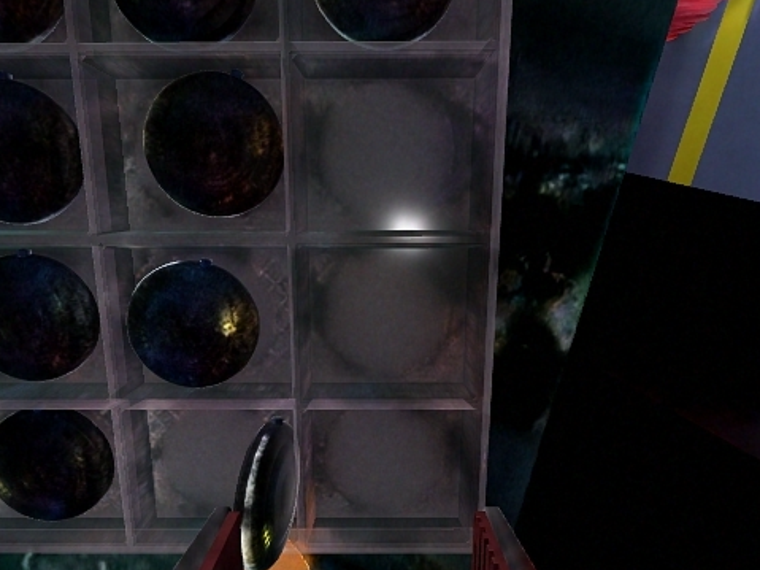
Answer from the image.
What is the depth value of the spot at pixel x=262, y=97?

133 mm.

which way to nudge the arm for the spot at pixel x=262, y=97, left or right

Left.

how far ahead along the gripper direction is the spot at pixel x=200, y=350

29 mm.

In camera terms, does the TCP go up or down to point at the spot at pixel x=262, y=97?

Up.

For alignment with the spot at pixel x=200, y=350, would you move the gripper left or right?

Left.

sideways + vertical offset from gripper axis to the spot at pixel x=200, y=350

54 mm left / 45 mm up.

